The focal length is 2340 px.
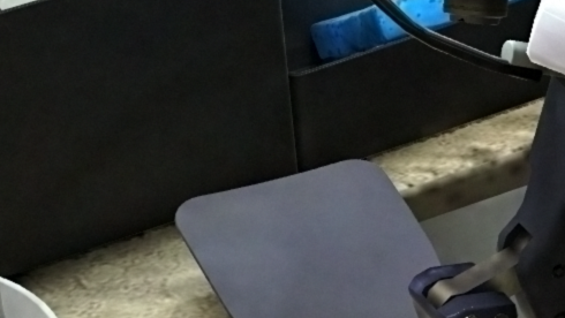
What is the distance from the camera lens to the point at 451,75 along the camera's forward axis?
3.316 ft

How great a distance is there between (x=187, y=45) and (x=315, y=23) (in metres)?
0.14

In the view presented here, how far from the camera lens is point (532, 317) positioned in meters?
0.71

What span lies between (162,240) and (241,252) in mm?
84

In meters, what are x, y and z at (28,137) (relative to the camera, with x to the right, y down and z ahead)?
(-0.101, -0.008, 0.926)

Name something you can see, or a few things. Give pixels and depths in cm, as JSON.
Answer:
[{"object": "gray utensil", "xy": [330, 292], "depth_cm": 87.7}]

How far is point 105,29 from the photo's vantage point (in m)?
0.92

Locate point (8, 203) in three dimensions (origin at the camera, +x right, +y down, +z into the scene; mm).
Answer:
(-109, 18, 934)

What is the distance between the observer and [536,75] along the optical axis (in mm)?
675

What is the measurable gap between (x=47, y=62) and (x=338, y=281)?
14.5cm

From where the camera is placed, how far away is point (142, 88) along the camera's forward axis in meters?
0.94

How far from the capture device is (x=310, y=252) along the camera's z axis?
2.922 ft

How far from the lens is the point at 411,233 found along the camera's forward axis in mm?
899

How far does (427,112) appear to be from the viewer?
101.3 centimetres
